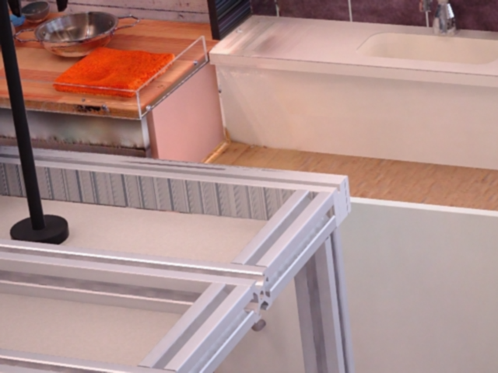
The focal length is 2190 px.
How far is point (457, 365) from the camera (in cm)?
245.4
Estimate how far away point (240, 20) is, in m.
2.608
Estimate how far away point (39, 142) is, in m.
2.510
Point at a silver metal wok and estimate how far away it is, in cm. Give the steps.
Position in the image: (61, 36)
Edges: (21, 42), (133, 26)
Apparent size = sqrt((133 - 21)^2 + (42 - 26)^2) = 113 px
Real size ≈ 13.3 cm
Distance from the camera = focal length * real size / apparent size = 2190 * 13.3 / 113 = 257.8 cm
